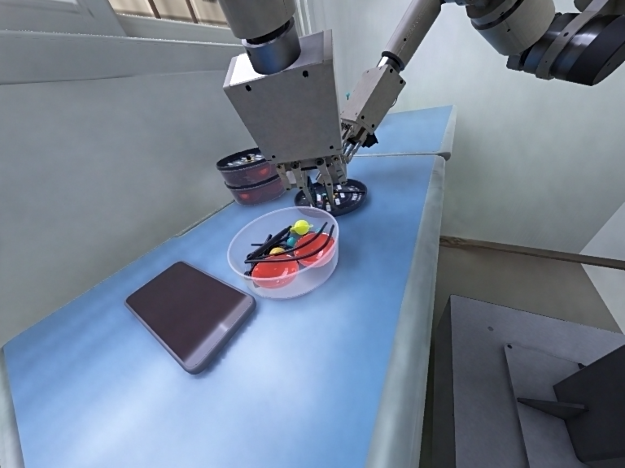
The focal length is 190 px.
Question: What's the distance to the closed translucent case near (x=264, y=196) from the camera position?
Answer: 37.3cm.

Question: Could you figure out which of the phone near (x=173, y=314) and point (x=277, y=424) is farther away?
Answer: The phone near (x=173, y=314).

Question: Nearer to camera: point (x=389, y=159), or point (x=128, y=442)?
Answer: Point (x=128, y=442).

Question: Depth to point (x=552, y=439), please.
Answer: 35.8cm.

